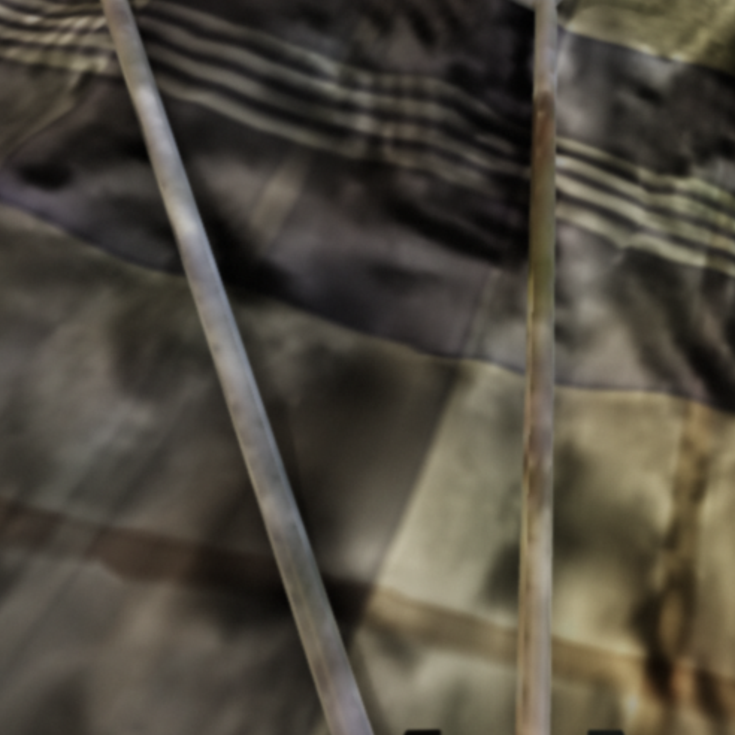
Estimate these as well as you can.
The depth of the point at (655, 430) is 17.3 cm.
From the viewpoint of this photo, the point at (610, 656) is 14.9 cm away.
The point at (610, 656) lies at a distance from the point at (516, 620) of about 2.6 cm.
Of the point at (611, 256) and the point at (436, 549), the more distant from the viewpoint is the point at (611, 256).
